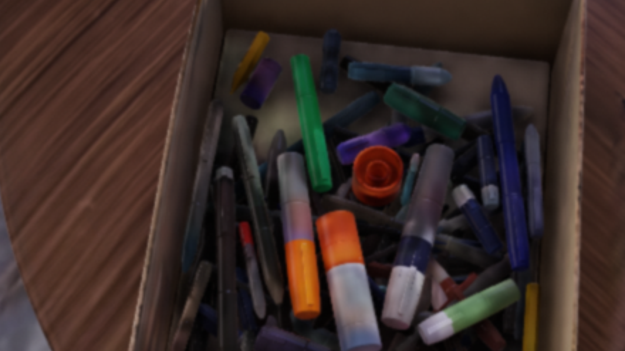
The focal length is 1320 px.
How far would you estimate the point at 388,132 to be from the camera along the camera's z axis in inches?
27.56

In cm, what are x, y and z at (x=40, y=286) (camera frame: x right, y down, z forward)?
(-14.4, 5.9, 71.2)

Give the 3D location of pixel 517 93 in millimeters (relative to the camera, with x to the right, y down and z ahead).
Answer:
(116, -47, 744)

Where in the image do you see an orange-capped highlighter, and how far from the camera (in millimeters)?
(301, 211), 677 millimeters

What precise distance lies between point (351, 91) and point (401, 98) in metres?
0.04

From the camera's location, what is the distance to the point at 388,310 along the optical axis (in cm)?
65.6

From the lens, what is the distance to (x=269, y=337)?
645 mm

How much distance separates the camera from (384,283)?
684 mm

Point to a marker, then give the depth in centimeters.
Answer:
(435,188), 68.2 centimeters

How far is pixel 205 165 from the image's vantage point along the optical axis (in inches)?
27.33

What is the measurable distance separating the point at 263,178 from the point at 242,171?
1.7cm

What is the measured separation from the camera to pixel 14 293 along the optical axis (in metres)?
1.24

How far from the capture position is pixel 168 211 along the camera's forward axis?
65.0cm

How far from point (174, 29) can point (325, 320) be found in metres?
0.21

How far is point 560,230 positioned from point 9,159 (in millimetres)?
305

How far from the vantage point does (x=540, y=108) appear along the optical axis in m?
0.74
